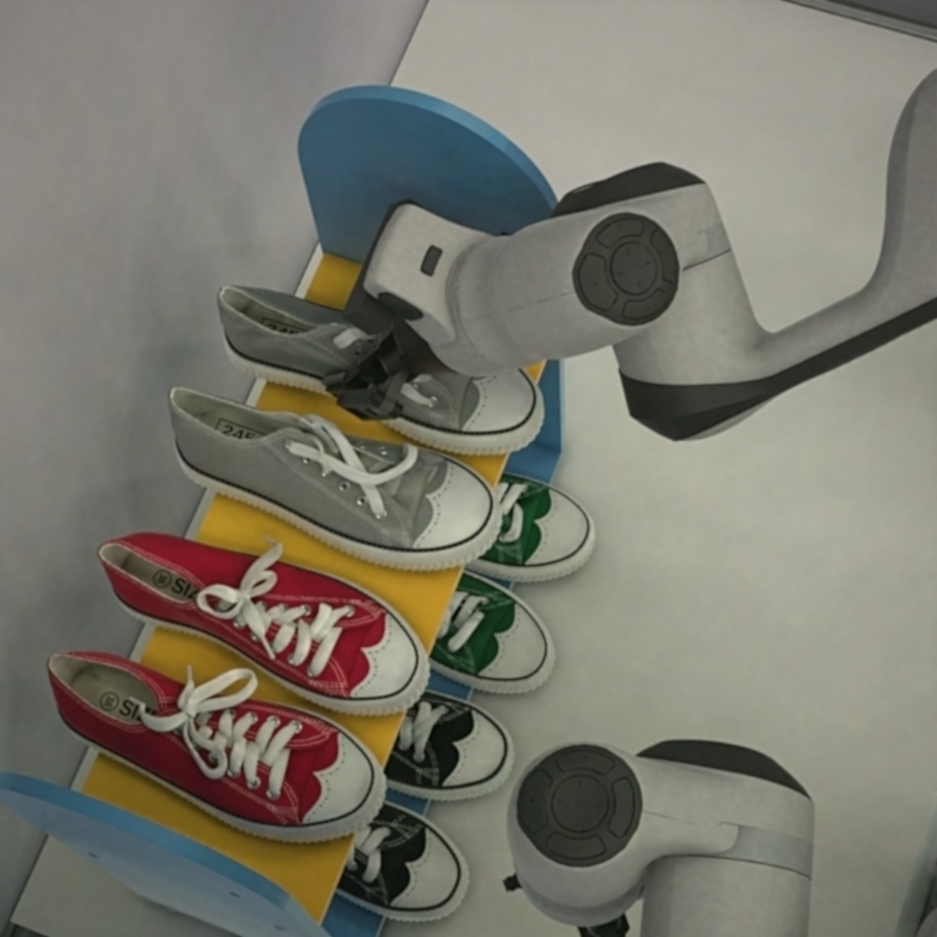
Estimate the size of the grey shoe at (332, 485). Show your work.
Actual span ≈ 24.9 cm
Edge pixels: (174, 437), (496, 535)
Apparent span = sqrt((496 - 174)^2 + (535 - 437)^2) = 337 px
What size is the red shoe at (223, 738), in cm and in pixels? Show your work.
Actual span ≈ 24.3 cm
Edge pixels: (67, 651), (371, 821)
Apparent span = sqrt((371 - 67)^2 + (821 - 651)^2) = 348 px
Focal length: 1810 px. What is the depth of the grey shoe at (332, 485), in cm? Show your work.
Distance from the camera = focal length * actual span / apparent span = 1810 * 24.9 / 337 = 133.7 cm
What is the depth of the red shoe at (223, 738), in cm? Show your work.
Distance from the camera = focal length * actual span / apparent span = 1810 * 24.3 / 348 = 126.4 cm
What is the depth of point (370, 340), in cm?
133.9
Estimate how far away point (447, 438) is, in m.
1.353
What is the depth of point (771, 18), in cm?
183.2
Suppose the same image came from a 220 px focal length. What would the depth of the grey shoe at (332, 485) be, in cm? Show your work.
Distance from the camera = focal length * actual span / apparent span = 220 * 24.9 / 337 = 16.3 cm
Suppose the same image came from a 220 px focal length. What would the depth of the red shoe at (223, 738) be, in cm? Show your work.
Distance from the camera = focal length * actual span / apparent span = 220 * 24.3 / 348 = 15.4 cm
